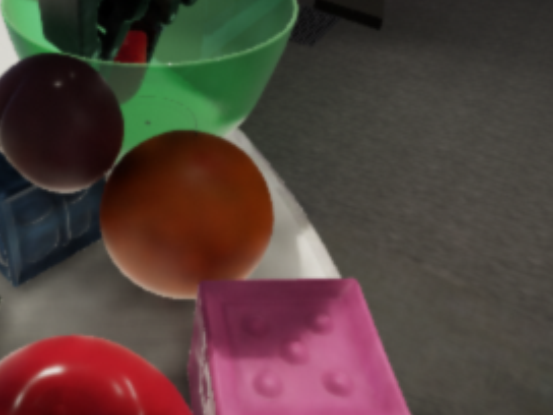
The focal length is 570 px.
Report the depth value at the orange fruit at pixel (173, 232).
Approx. 20.3 cm
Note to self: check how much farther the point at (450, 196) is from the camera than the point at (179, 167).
Approx. 192.5 cm
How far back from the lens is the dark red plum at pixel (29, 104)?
Approx. 17.8 cm
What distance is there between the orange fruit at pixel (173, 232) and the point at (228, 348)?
Approx. 4.9 cm
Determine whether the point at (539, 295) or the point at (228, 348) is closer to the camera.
The point at (228, 348)
